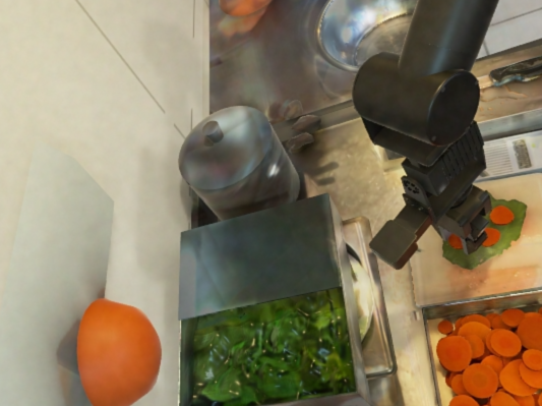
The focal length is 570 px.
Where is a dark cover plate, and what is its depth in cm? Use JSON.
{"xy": [240, 252], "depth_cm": 85.1}
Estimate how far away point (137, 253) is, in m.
0.860
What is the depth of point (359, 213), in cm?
97.6
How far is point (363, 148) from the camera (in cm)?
103.7
